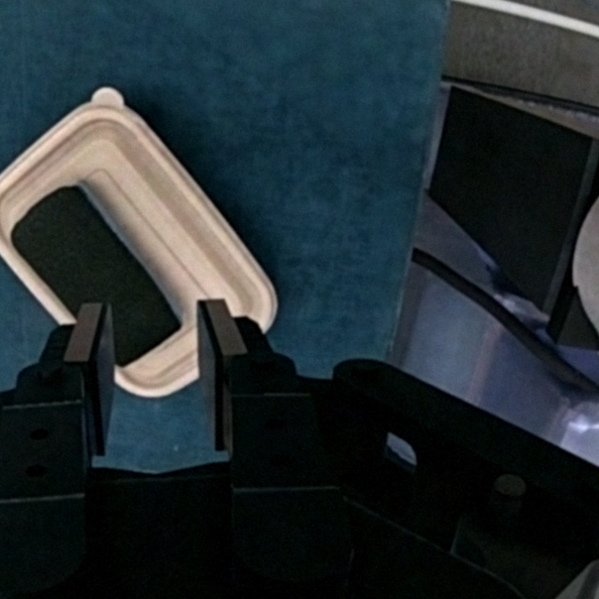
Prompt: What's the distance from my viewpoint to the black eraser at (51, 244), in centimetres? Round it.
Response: Looks like 34 centimetres.

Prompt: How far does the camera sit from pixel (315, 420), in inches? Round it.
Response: About 3 inches.

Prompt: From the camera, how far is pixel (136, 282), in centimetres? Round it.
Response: Close to 35 centimetres.

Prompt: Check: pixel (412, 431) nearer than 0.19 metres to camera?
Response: yes

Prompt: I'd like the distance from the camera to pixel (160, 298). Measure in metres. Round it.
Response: Pixel (160, 298) sits about 0.36 metres away.

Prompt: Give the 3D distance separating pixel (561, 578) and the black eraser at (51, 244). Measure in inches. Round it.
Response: Estimated: 13 inches.

